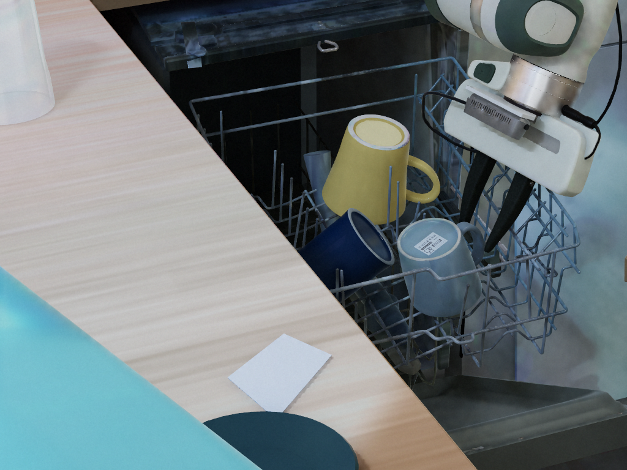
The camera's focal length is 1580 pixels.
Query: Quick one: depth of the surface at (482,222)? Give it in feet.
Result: 6.8
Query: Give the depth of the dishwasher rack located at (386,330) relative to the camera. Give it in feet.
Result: 6.1
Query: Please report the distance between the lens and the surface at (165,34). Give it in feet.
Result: 6.4
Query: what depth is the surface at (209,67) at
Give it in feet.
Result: 8.5
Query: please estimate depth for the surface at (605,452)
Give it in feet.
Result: 8.4
